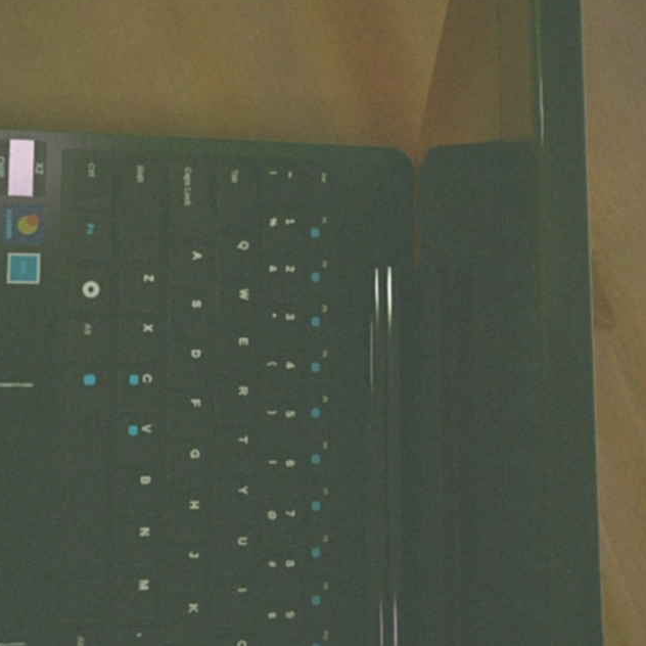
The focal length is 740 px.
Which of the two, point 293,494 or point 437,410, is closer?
point 437,410

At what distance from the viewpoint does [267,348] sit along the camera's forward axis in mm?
265

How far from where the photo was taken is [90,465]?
9.90 inches

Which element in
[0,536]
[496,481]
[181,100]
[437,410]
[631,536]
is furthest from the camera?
[631,536]

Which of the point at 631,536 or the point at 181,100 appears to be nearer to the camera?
the point at 181,100

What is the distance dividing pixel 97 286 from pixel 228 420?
0.212ft

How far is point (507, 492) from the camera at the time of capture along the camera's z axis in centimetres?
10.4

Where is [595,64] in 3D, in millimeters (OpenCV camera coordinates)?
(124, -117, 339)

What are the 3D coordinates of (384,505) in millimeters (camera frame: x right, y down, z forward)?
(22, 65, 264)

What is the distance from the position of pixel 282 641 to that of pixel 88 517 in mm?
79

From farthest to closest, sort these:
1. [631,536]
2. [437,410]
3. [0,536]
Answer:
[631,536], [0,536], [437,410]

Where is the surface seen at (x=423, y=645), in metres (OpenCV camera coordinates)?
(0.034, 0.109, 0.251)

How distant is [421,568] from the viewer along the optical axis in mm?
254

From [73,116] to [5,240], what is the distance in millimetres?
58

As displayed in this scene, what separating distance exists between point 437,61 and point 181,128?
12.8 centimetres

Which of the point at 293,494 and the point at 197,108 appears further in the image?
the point at 197,108

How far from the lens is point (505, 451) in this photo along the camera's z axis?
0.11 metres

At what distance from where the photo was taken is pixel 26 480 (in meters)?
0.25

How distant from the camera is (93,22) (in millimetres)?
285

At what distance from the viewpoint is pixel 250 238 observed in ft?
0.88

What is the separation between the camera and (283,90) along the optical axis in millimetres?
301

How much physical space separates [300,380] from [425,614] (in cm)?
8.9

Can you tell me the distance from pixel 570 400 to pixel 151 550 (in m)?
0.20
